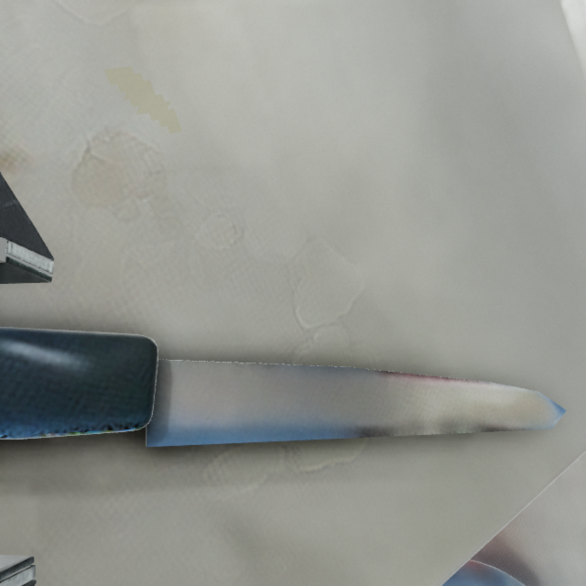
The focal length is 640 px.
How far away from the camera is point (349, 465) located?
0.974ft

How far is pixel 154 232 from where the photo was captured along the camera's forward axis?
0.260 metres

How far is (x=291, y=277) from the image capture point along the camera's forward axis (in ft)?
0.968

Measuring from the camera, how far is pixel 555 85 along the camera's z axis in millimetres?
446

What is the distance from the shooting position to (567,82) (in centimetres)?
45.6

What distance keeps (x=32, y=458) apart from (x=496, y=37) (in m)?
0.371

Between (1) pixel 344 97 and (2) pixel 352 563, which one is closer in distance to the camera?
(2) pixel 352 563

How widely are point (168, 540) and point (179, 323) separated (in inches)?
3.30

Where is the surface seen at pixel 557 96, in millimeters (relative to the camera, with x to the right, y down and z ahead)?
(184, -137, 446)

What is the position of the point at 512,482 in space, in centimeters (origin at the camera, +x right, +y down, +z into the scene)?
(12.3, 10.7, 35.8)

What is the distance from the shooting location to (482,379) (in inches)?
14.06

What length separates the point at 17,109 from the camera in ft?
0.779

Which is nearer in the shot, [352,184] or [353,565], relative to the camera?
[353,565]

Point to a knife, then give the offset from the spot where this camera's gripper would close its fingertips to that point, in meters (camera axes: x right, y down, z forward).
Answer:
[246,400], offset (0.053, 0.013, 0.098)

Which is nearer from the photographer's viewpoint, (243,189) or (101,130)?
(101,130)

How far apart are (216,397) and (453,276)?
17.0 centimetres

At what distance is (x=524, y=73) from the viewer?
427mm

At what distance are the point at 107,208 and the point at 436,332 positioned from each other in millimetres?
184
